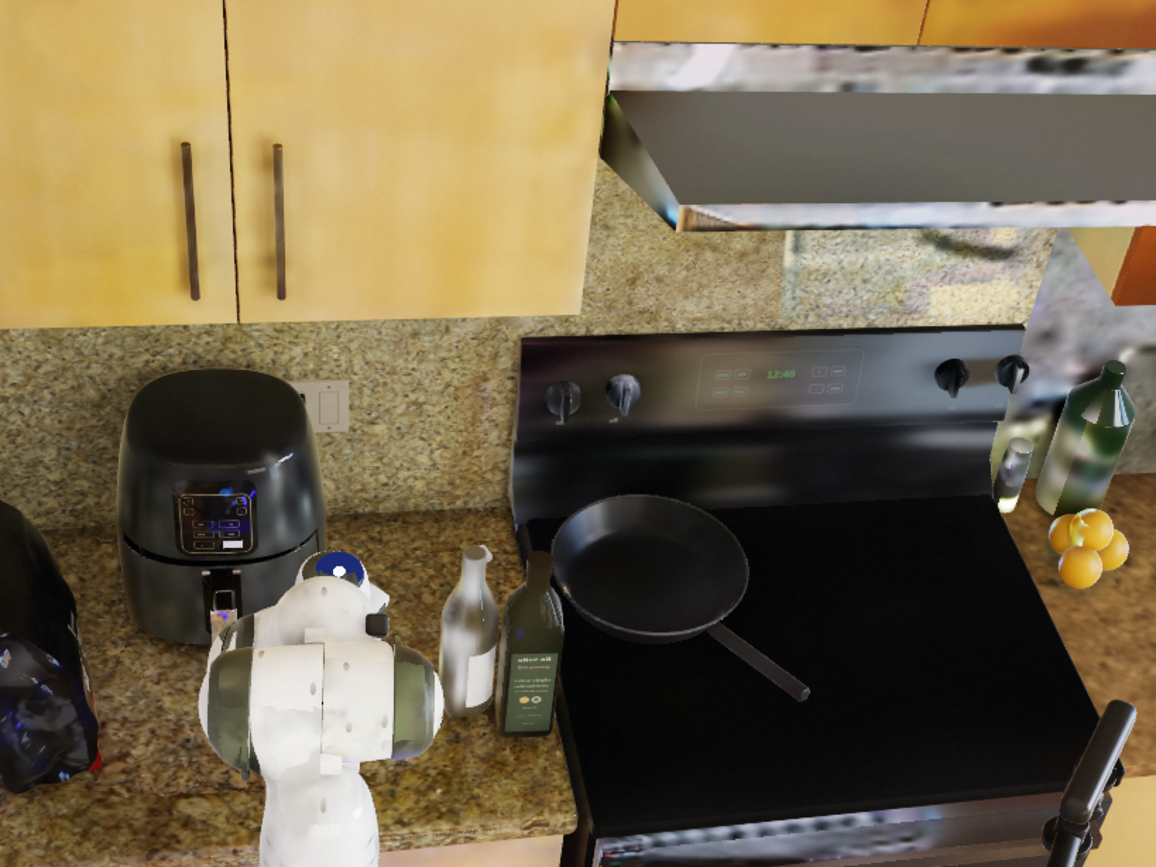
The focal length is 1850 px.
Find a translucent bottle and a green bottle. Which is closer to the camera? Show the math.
Translucent bottle: pixel (474, 629), depth ≈ 240.3 cm
Green bottle: pixel (1093, 453), depth ≈ 289.9 cm
Compare the depths: 240.3 < 289.9
Closer to the camera: translucent bottle
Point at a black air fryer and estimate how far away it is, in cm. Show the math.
Pixel: (203, 438)
Edges: (118, 467), (320, 462)
Span in pixels = √((320 − 118)² + (467 − 462)²) = 202 px
True span ≈ 25.5 cm
Depth = focal length × true span / span in pixels = 1850 × 25.5 / 202 = 233.5 cm
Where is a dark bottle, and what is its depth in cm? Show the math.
Pixel: (532, 609)
Edges: (500, 654), (561, 660)
Span in pixels = √((561 − 500)² + (660 − 654)²) = 61 px
True span ≈ 8.1 cm
Depth = focal length × true span / span in pixels = 1850 × 8.1 / 61 = 245.7 cm
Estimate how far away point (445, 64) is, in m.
1.968
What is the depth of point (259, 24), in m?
1.889
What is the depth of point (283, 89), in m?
1.946
